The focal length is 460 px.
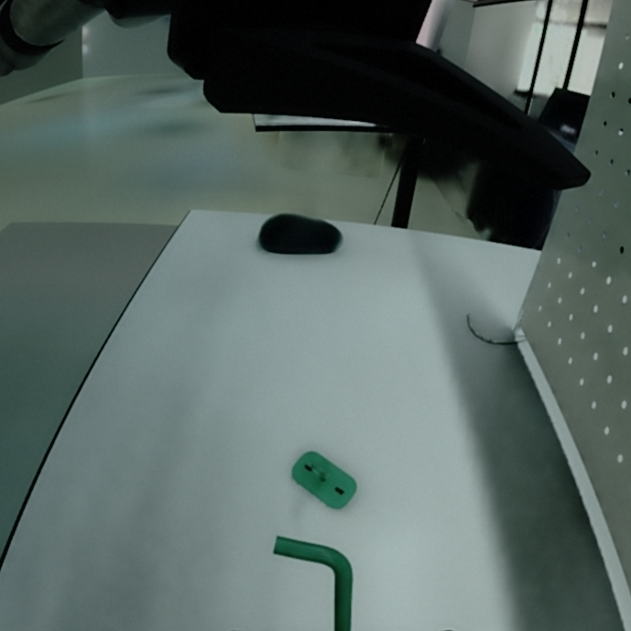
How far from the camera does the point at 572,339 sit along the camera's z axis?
13.28 inches

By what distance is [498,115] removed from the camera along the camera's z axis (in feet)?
0.275

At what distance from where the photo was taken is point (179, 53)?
0.108 meters

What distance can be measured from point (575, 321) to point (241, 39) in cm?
34.4

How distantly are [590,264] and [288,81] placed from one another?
324 mm

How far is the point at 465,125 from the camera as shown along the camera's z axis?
0.071m

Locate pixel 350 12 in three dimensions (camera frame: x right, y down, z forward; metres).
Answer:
(0.010, -0.097, 0.127)

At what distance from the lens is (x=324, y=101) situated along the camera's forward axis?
0.271 feet

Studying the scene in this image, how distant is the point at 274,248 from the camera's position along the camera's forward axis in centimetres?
53.7

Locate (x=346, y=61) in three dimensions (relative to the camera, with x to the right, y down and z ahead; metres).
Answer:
(0.006, -0.049, 0.081)

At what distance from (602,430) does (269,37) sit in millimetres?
319

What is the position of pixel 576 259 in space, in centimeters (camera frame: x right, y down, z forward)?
(21.6, -5.0, 34.2)

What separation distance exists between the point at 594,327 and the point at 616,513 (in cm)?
13.9

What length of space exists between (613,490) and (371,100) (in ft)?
0.988

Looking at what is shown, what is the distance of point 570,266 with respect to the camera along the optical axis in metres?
0.352

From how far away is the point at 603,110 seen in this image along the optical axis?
11.79 inches

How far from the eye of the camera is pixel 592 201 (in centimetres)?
32.0
